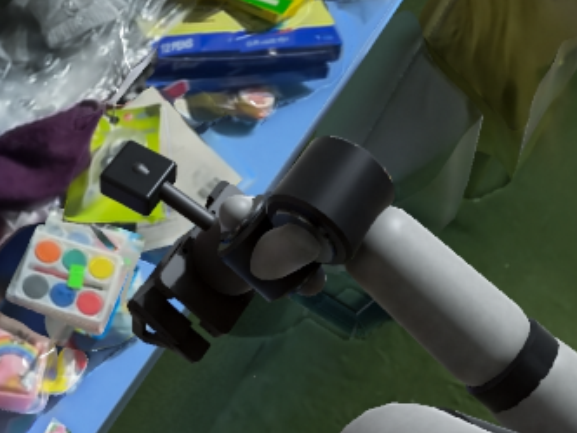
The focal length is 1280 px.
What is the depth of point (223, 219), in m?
0.83
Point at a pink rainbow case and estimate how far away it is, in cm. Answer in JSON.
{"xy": [25, 364], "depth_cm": 111.9}
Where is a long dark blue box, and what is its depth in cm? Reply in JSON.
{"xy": [289, 75], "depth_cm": 134.8}
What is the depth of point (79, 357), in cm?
117.3
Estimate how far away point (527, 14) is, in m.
2.09
